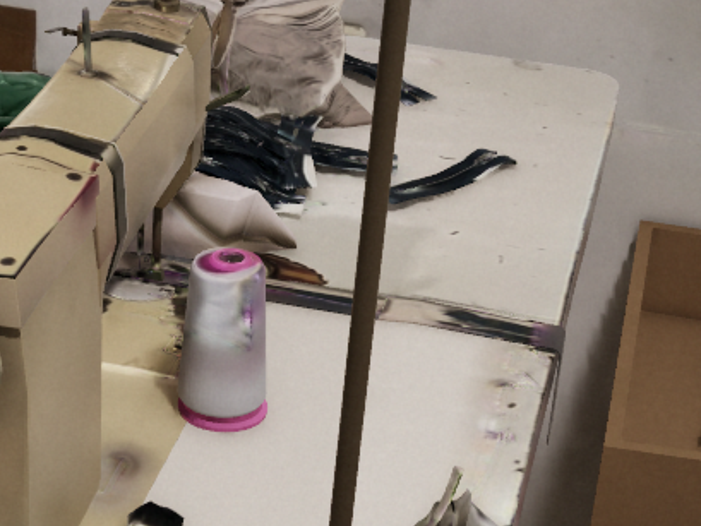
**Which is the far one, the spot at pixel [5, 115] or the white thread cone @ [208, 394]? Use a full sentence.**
For the spot at pixel [5, 115] versus the white thread cone @ [208, 394], the deeper object is the spot at pixel [5, 115].

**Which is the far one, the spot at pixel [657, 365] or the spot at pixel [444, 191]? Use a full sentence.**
For the spot at pixel [657, 365] versus the spot at pixel [444, 191], the deeper object is the spot at pixel [657, 365].

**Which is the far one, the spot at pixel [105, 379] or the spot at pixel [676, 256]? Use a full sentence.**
For the spot at pixel [105, 379] versus the spot at pixel [676, 256], the deeper object is the spot at pixel [676, 256].

